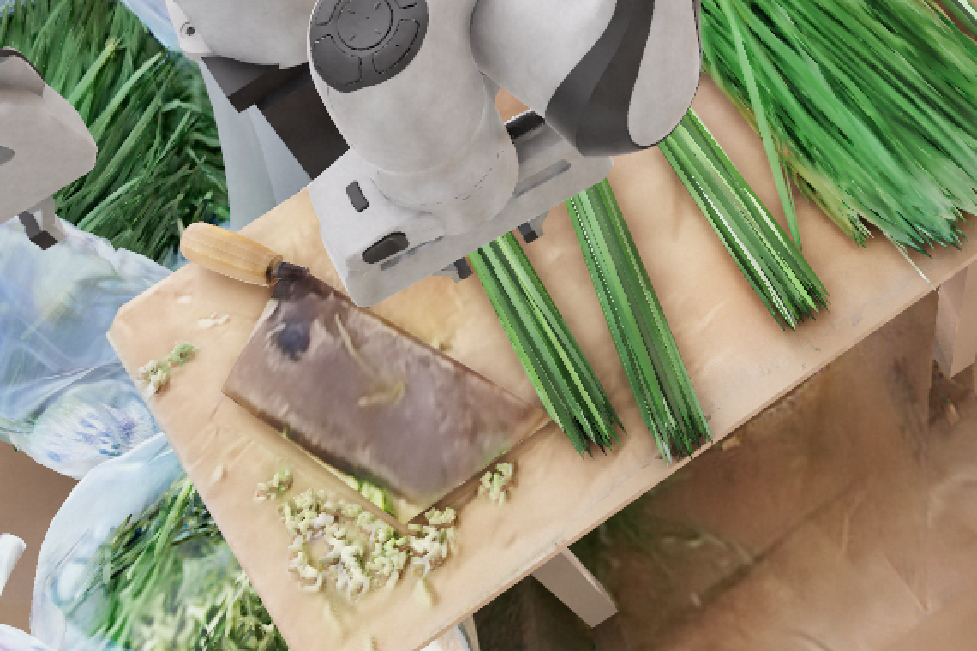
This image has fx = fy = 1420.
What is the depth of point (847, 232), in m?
1.044
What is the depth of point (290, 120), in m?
1.179
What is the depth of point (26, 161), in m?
0.688
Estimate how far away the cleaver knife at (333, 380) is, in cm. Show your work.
Actual span ≈ 11.4 cm
Edge pixels: (294, 445), (375, 313)
Span in the image = √((375 − 294)² + (445 − 313)²) = 155 px
Distance from the camera = focal length × actual span ÷ span in the image = 1420 × 11.4 ÷ 155 = 104.4 cm
